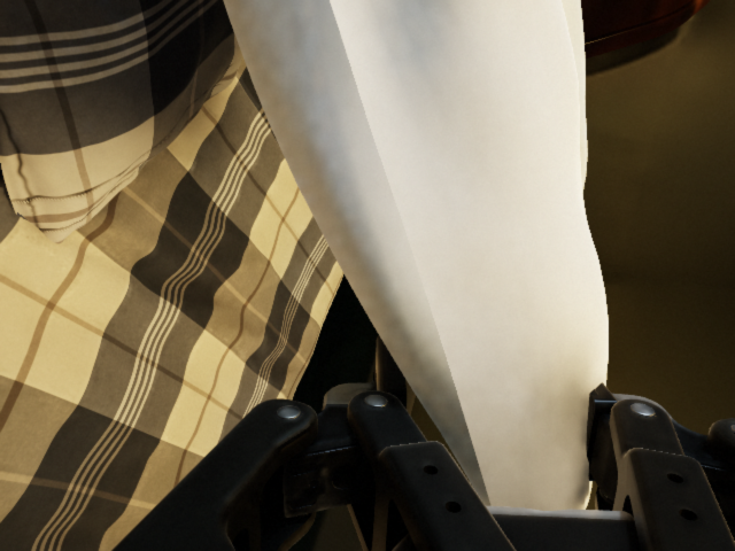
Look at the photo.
If I'm looking through this camera, how far away is pixel (128, 527)?
(A) 0.23 m
(B) 0.71 m
(C) 0.40 m
(D) 1.24 m
B
What's the camera depth reading for pixel (311, 219)?
(A) 1.02 m
(B) 0.36 m
(C) 0.61 m
(D) 1.70 m
A
Does the camera see pixel (54, 418) at a greater distance than pixel (309, 39)?
(A) Yes
(B) No
A
Estimate depth: pixel (490, 188).
(A) 0.12 m
(B) 0.08 m
A
Pixel (432, 38) is how far from the camera?
(A) 0.12 m
(B) 0.07 m
A
